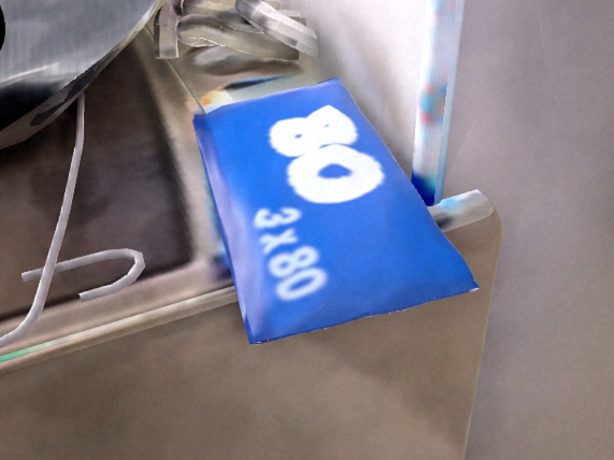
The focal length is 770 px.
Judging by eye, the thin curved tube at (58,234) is ten inches from the camera.
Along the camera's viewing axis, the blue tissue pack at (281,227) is nine inches out.
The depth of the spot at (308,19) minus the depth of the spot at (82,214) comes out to three inches.
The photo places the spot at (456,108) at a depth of ten inches.
